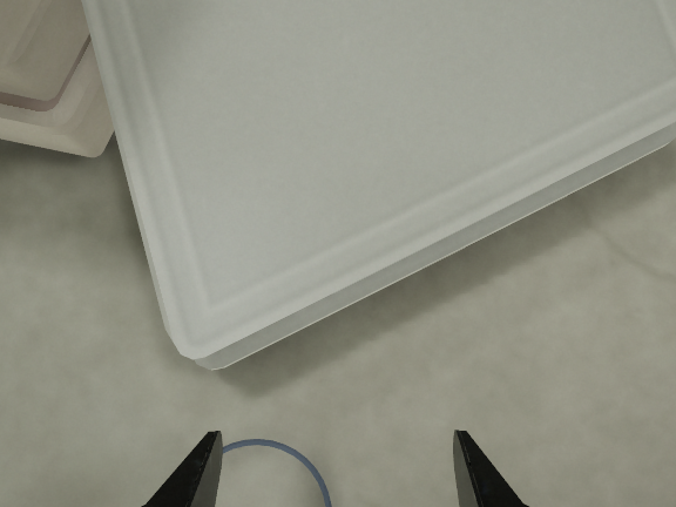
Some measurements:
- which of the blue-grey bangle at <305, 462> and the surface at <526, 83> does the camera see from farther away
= blue-grey bangle at <305, 462>
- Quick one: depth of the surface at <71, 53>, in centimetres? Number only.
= 24.3
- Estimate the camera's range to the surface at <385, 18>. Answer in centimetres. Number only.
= 22.9
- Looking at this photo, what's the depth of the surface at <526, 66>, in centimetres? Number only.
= 22.7
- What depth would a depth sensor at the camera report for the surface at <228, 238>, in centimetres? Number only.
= 21.6
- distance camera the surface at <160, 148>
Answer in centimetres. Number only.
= 22.1
